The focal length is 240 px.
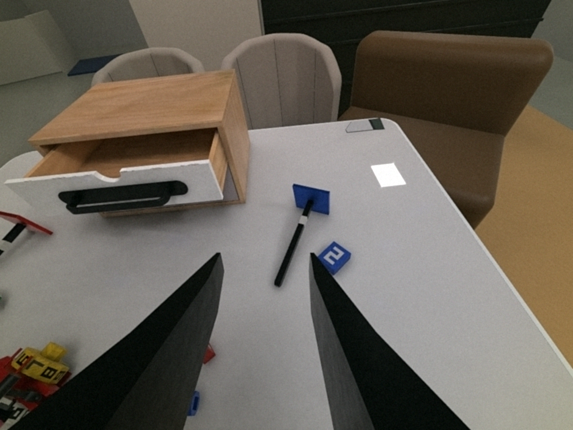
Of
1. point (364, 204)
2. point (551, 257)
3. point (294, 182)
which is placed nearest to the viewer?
point (364, 204)

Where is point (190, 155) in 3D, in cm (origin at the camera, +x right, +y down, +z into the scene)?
(-19.9, -12.2, 50.2)

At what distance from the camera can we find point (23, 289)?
464 millimetres

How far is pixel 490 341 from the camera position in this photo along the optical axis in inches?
13.64

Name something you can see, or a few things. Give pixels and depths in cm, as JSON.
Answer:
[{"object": "blue stand", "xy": [302, 196], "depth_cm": 50.6}, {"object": "yellow wheel", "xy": [52, 369], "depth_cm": 32.7}, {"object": "wooden drawer cabinet", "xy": [131, 133], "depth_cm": 42.7}, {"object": "red stand", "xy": [25, 224], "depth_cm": 51.8}]

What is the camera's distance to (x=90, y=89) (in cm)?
57.3

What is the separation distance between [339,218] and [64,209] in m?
0.511

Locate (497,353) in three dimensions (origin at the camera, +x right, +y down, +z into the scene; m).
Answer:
(0.293, 0.192, 0.336)

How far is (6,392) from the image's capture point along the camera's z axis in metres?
0.273

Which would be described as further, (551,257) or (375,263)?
(551,257)

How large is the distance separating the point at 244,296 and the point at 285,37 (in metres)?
1.098

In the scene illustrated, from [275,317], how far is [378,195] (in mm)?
353

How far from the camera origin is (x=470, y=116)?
1.026 meters

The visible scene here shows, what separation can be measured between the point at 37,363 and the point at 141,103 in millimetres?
459

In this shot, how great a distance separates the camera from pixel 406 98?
3.658 ft

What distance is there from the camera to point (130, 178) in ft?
1.245

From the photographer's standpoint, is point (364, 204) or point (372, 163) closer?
point (364, 204)

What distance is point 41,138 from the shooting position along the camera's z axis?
0.427 meters
